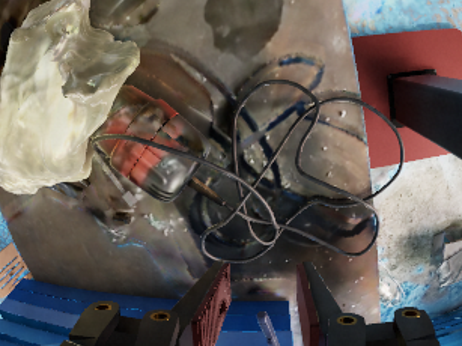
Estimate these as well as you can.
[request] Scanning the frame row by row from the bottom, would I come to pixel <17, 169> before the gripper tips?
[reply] no
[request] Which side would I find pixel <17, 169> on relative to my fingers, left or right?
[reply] left
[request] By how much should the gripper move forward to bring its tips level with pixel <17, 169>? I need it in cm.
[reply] 11.6
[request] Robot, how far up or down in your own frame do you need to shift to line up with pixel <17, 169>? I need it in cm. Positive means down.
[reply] -5.3
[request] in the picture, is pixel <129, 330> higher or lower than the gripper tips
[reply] lower
